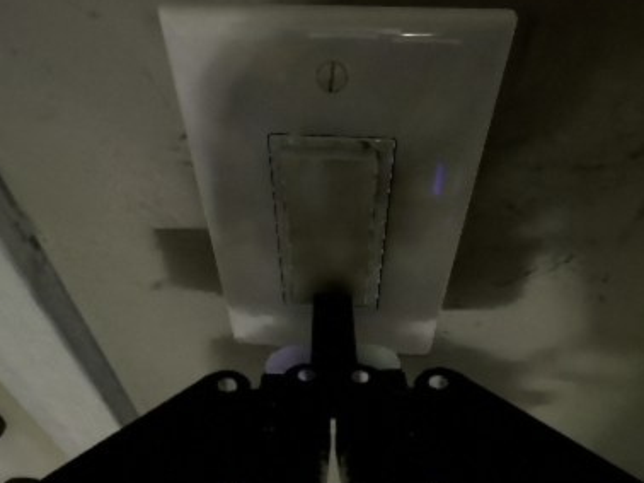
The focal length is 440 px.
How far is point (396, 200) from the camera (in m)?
0.124
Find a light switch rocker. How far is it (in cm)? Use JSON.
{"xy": [322, 234], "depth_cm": 13.2}
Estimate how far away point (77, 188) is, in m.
0.140
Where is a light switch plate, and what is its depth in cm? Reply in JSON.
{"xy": [375, 72], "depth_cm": 10.1}
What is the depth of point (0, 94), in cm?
12.1
